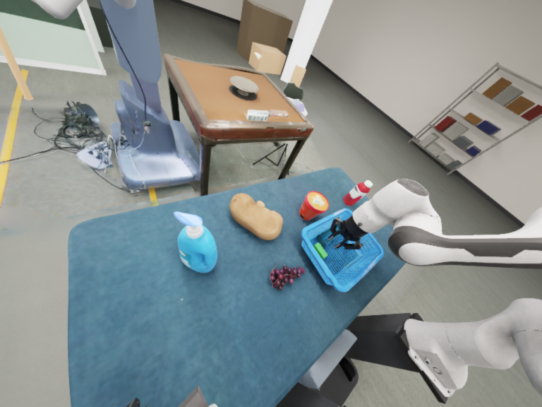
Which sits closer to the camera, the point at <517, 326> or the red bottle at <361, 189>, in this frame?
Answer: point at <517, 326>
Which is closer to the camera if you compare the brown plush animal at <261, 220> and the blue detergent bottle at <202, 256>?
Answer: blue detergent bottle
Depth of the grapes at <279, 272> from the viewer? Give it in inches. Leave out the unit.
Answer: 25.2
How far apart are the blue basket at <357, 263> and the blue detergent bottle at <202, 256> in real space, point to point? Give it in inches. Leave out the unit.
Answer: 25.8
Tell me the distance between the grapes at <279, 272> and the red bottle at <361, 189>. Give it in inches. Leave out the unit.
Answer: 25.1
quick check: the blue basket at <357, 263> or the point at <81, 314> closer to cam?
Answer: point at <81, 314>
